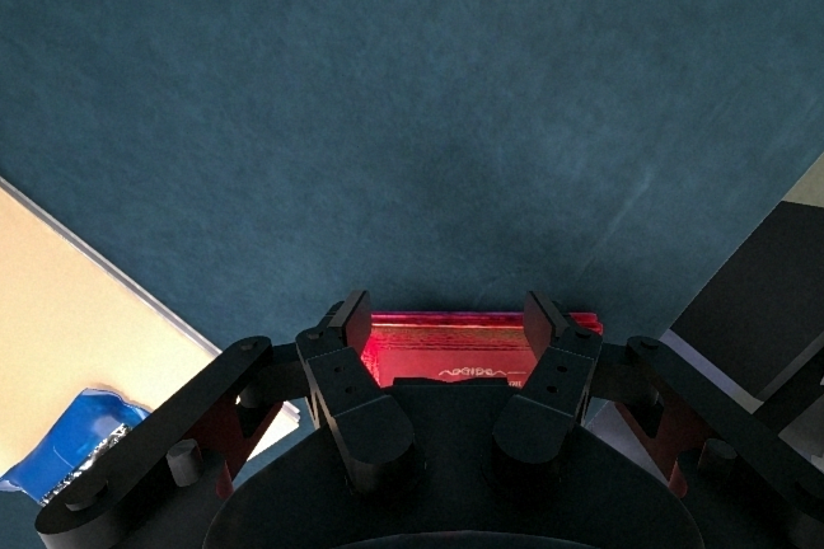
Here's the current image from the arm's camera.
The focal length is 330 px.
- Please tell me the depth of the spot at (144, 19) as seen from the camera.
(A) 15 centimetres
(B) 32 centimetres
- (A)
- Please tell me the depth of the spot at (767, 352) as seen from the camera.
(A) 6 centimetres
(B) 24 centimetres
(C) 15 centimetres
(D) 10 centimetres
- (B)
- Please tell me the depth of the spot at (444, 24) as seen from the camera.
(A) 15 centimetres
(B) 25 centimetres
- (A)
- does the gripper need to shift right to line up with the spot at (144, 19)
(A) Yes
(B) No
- (B)
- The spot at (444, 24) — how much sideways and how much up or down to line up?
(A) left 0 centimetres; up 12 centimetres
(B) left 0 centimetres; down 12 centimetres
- (A)
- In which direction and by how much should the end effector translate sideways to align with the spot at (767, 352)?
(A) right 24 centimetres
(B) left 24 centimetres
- (A)
